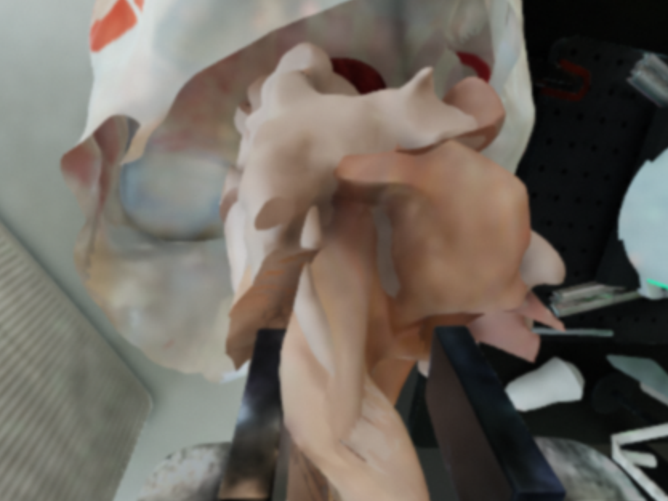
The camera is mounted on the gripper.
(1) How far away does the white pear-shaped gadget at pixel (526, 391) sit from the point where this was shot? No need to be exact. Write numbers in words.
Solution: forty-three centimetres
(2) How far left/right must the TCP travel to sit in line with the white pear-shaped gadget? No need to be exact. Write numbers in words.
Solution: twenty-two centimetres right
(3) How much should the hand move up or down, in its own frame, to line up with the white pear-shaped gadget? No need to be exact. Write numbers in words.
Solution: twenty-eight centimetres down
